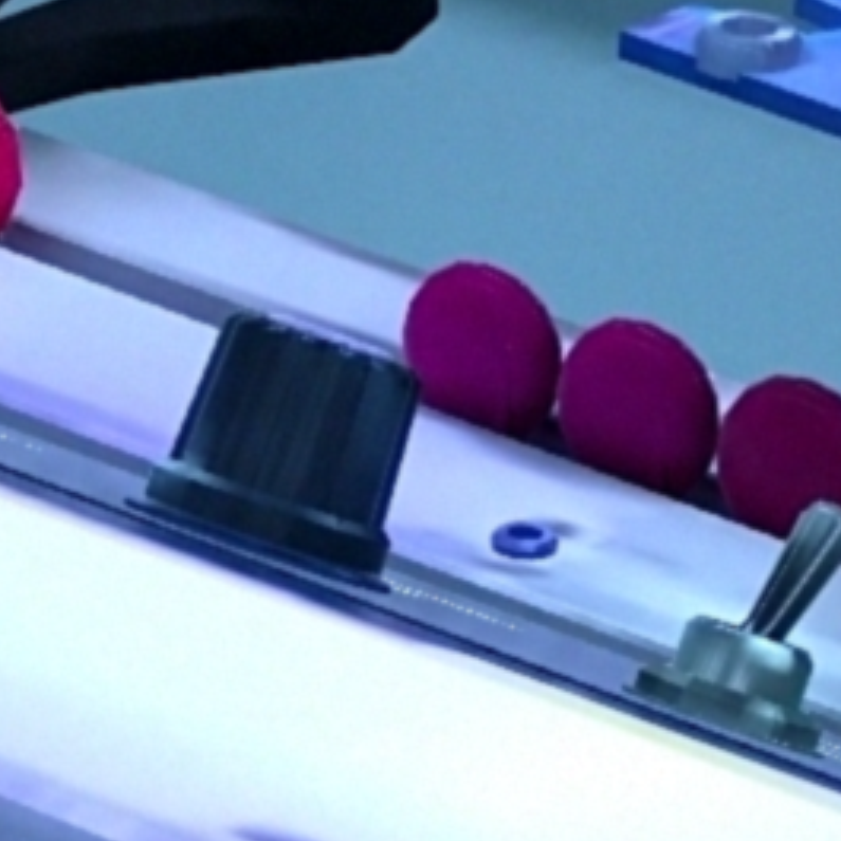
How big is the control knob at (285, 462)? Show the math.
Physical size ≈ 2.1 cm
Edge pixels: (260, 539), (330, 330)
Size in the image = √((330 - 260)² + (539 - 330)²) = 220 px
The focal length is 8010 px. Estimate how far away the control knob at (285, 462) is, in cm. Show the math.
Depth = focal length · physical size / size in the image = 8010 · 2.1 / 220 = 76.5 cm
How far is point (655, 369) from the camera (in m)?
0.831
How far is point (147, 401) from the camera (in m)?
0.846
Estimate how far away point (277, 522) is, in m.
0.723
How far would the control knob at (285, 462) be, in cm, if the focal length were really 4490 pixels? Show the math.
Depth = focal length · physical size / size in the image = 4490 · 2.1 / 220 = 42.9 cm
